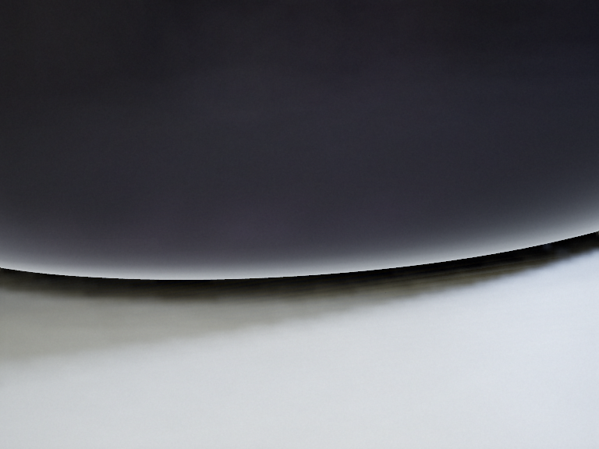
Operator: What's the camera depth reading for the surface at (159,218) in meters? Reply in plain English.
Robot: That's 0.182 m.
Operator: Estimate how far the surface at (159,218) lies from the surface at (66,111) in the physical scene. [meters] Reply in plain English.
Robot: Looks like 0.023 m.
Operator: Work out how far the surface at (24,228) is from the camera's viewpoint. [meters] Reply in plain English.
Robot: Roughly 0.191 m from the viewpoint.
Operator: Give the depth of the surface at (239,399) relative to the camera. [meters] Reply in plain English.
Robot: Approximately 0.148 m.
